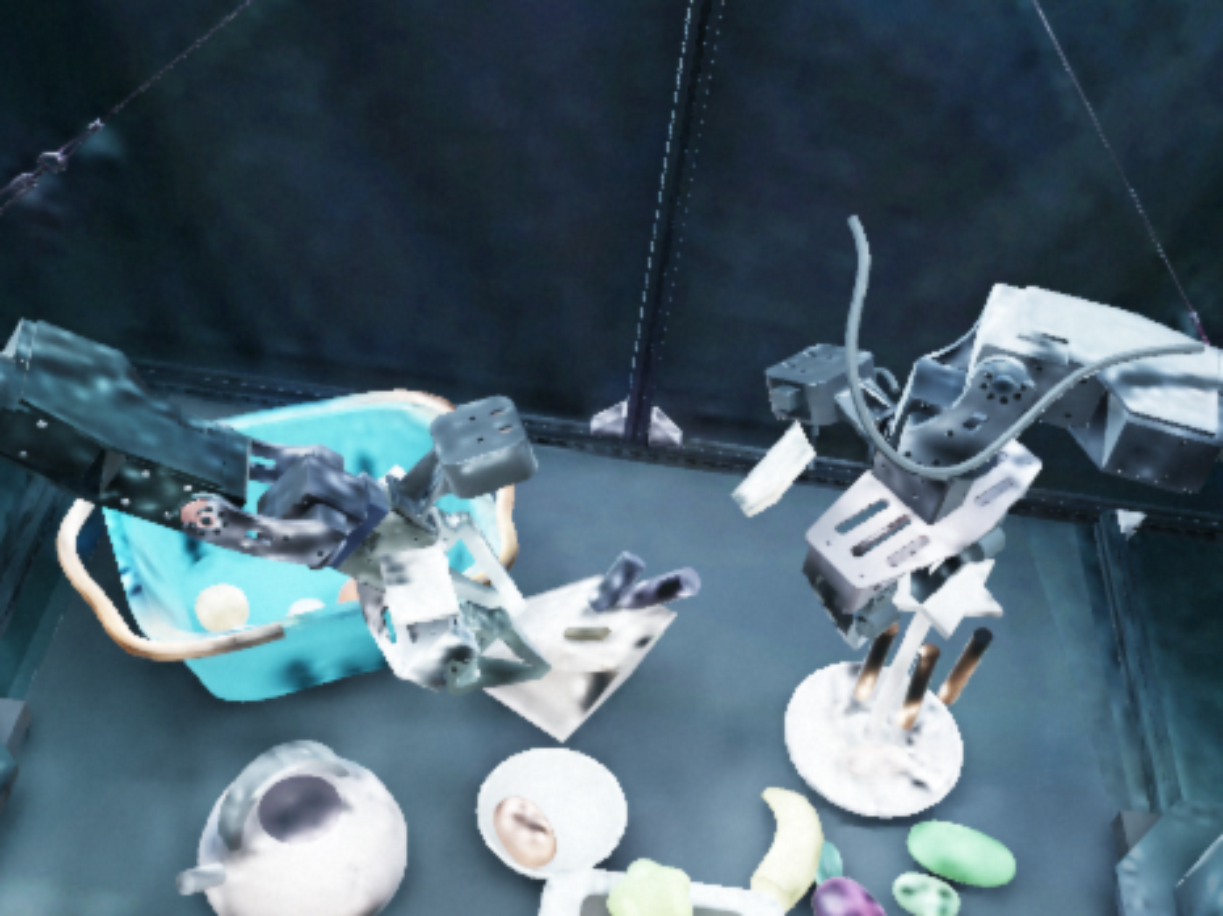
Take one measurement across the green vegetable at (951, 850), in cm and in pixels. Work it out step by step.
Actual size: about 7.7 cm
Edge pixels: (910, 834), (1012, 874)
Size in pixels = sqrt((1012 - 910)^2 + (874 - 834)^2) = 110 px
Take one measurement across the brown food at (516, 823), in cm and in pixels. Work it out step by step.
Actual size: about 5.5 cm
Edge pixels: (496, 803), (553, 860)
Size in pixels = sqrt((553 - 496)^2 + (860 - 803)^2) = 81 px
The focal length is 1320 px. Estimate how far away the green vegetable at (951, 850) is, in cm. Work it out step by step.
Depth = focal length * actual size / size in pixels = 1320 * 7.7 / 110 = 92.4 cm
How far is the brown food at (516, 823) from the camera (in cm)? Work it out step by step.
Depth = focal length * actual size / size in pixels = 1320 * 5.5 / 81 = 89.6 cm
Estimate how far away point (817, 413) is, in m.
0.697
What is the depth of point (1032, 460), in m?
0.732
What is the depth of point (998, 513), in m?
0.704
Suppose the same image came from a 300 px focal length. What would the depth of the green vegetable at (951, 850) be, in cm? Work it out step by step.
Depth = focal length * actual size / size in pixels = 300 * 7.7 / 110 = 21.0 cm
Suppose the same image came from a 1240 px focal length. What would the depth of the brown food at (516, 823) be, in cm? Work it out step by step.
Depth = focal length * actual size / size in pixels = 1240 * 5.5 / 81 = 84.2 cm
